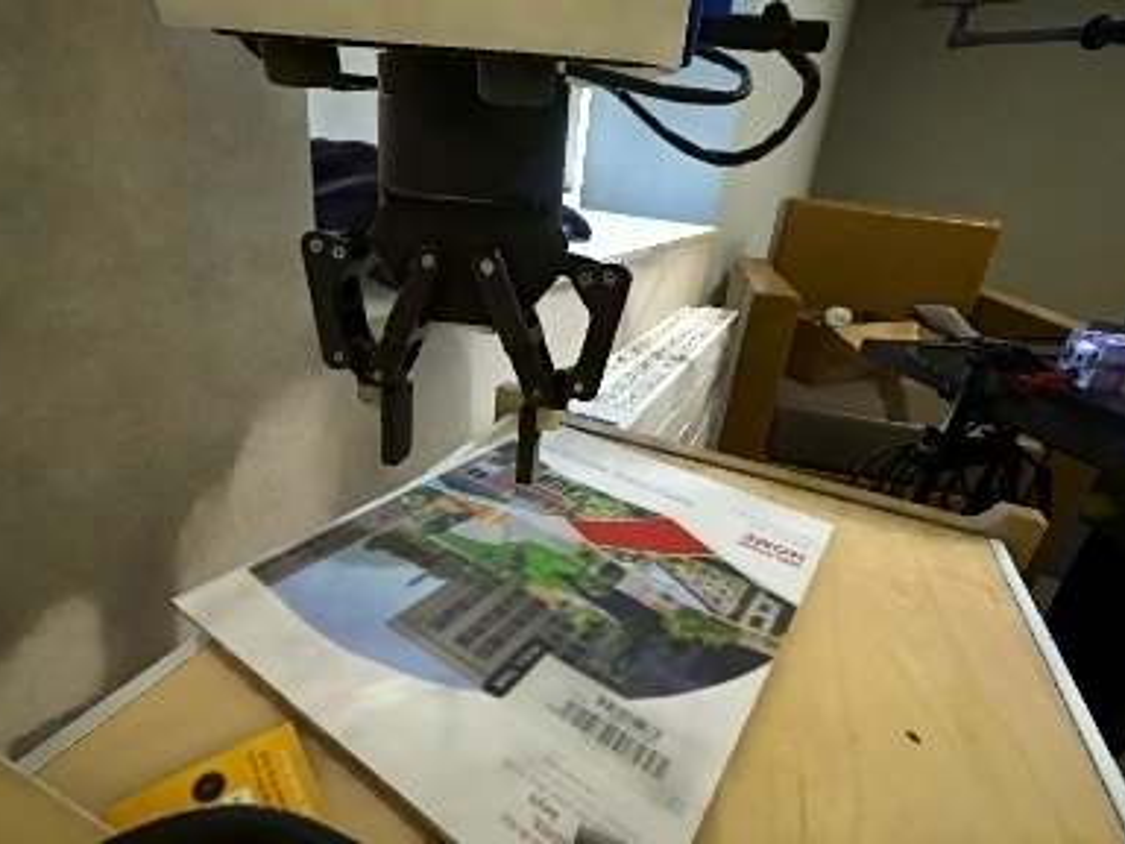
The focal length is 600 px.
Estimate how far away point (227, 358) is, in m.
0.340
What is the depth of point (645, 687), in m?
0.237
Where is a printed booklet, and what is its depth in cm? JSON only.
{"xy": [578, 666], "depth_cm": 24.4}
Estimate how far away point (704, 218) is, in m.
1.507
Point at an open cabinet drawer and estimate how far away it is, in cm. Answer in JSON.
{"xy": [930, 643], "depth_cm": 28.5}
